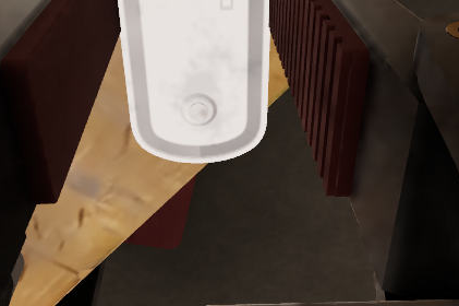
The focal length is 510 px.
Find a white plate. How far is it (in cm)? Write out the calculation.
Position in the image: (193, 6)
Opposite edges: (121, 37), (270, 37)
Span in the image = 270 − 121 = 149 px
Physical span ≈ 3.7 cm
Distance from the camera = focal length × physical span / span in the image = 510 × 3.7 / 149 = 12.7 cm
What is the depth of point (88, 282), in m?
0.700
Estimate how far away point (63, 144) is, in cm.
7.3
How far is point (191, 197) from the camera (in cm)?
113.8
